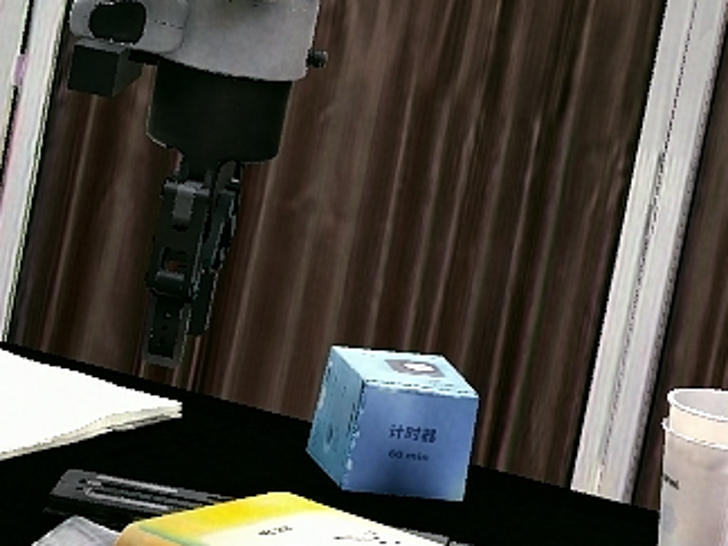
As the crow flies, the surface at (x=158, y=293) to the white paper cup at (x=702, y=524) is 0.35 meters.
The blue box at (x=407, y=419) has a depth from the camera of 2.16 meters.
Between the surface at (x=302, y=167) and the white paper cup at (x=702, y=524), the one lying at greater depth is the surface at (x=302, y=167).
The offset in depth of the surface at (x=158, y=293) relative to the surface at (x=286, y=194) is -0.76 meters.
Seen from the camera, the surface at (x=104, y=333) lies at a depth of 2.77 meters.
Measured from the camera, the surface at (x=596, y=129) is 2.67 meters away.
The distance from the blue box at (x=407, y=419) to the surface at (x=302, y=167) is 0.59 meters.
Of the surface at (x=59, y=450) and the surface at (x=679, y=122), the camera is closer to the surface at (x=59, y=450).
